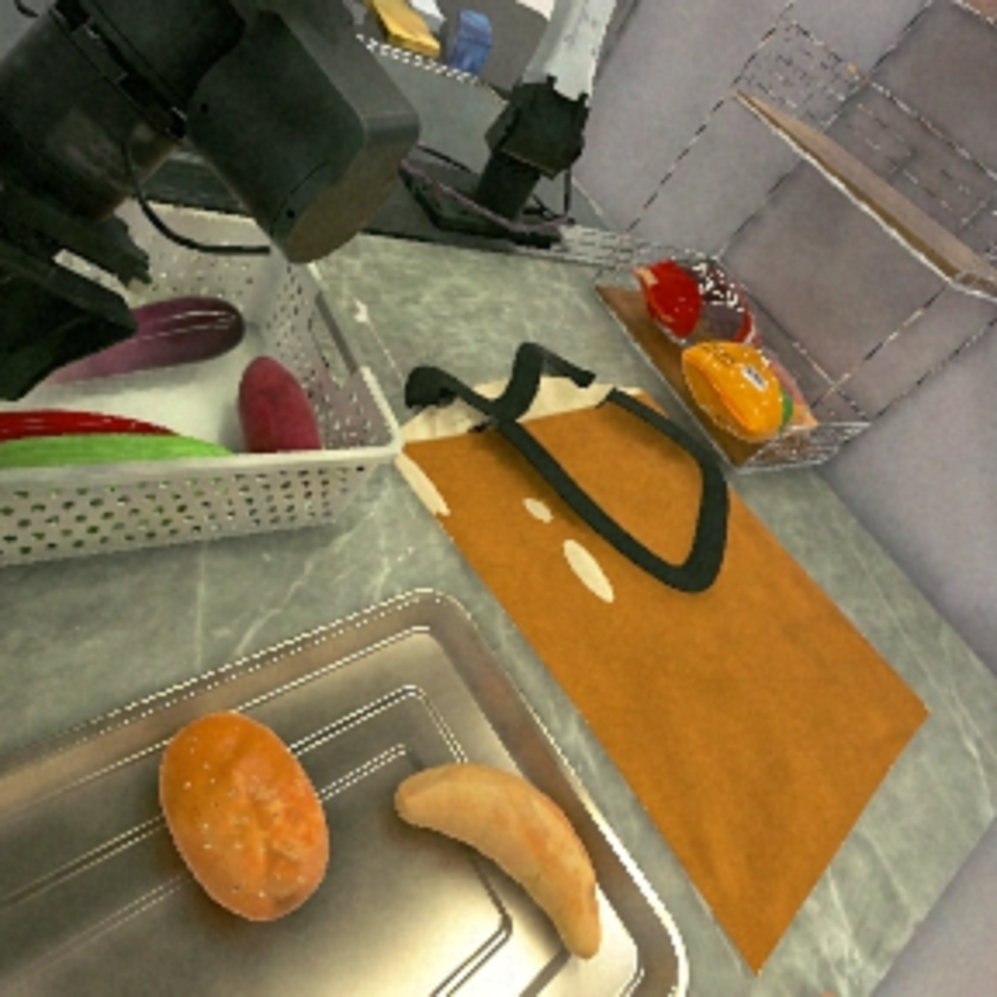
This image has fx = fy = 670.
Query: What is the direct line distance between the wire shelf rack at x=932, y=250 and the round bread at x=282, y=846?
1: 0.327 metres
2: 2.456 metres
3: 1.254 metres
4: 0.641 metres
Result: 4
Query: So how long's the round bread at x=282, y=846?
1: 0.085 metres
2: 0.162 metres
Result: 1
